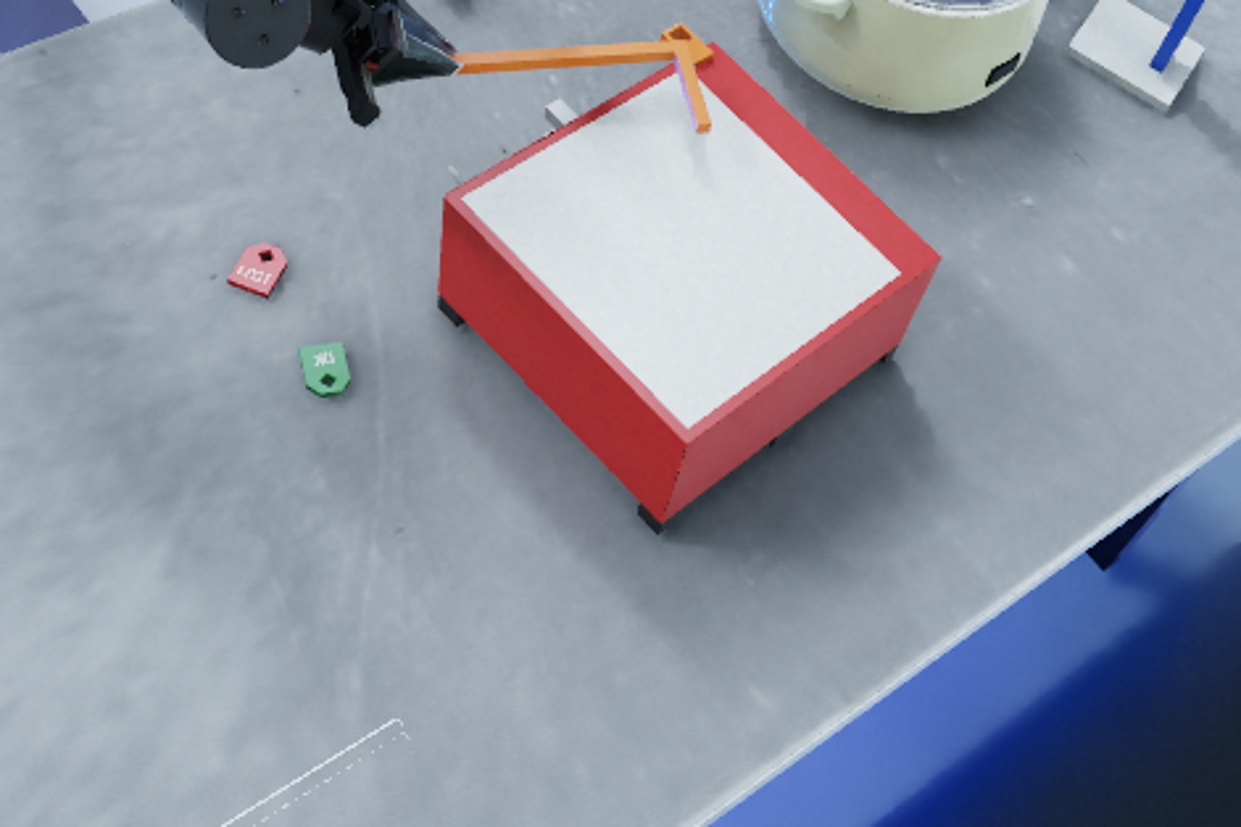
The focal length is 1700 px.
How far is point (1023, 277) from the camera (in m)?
1.39
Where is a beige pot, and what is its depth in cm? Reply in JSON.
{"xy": [973, 59], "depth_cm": 137.9}
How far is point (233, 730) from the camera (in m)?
1.06
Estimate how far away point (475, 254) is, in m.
1.15
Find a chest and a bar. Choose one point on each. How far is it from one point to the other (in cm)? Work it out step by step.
Chest: at (617, 301), depth ≈ 112.5 cm
Bar: at (557, 61), depth ≈ 116.5 cm
Difference in the image plane ≈ 17.5 cm
Depth difference = 116.5 − 112.5 = 4.0 cm
Total distance = √(difference in the image plane² + depth difference²) = √(17.5² + 4.0²) = 18.0 cm
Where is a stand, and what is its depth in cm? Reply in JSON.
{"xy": [1147, 69], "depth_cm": 152.7}
